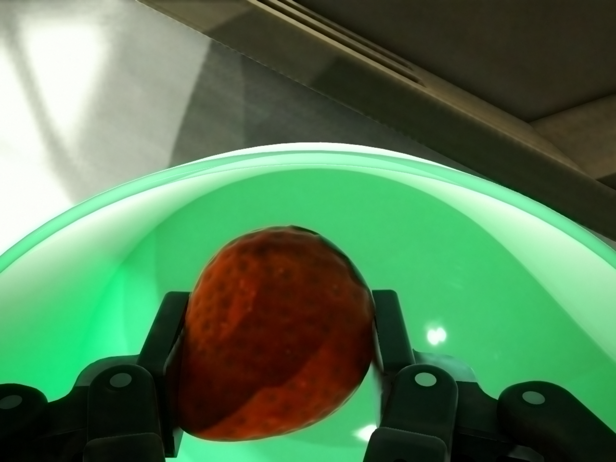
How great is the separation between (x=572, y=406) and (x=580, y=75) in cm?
8.8

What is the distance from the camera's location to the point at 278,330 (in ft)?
0.475

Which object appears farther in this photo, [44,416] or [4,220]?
[4,220]

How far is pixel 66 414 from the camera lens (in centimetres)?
13.1

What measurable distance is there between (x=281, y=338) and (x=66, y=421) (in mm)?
44

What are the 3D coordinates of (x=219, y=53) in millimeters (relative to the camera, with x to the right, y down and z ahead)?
(-22, -45, 178)

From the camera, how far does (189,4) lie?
0.122 meters

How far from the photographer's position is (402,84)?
0.127m

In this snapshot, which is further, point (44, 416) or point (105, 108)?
point (105, 108)

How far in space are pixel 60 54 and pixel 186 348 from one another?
0.275 feet

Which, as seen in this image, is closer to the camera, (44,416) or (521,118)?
(44,416)

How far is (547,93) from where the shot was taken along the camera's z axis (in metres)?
0.175

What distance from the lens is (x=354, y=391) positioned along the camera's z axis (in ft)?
0.523

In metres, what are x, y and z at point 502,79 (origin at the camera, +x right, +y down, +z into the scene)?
(0.048, -0.037, 0.174)

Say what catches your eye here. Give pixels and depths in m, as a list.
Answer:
- red fruit [293,289]: 0.147 m

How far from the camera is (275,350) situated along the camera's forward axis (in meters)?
0.144

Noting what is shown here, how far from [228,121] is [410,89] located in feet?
0.229

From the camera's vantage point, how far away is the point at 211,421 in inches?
5.71
